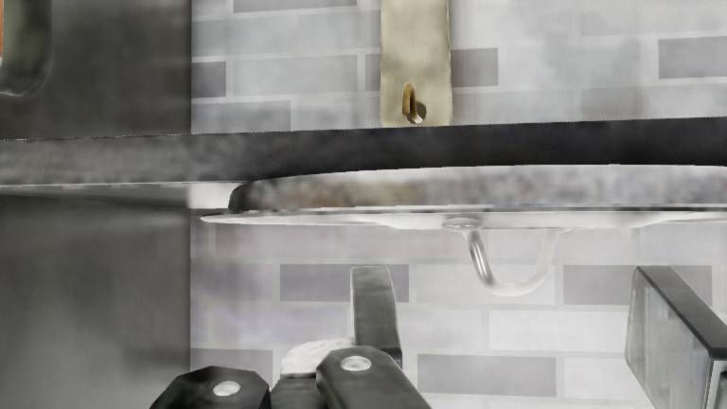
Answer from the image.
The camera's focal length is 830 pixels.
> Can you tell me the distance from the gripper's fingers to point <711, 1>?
13.7 centimeters
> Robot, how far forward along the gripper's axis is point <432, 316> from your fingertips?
8.5 centimeters
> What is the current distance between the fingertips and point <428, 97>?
10.2 centimeters
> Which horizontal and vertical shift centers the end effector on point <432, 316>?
left 0.6 centimeters, down 4.4 centimeters
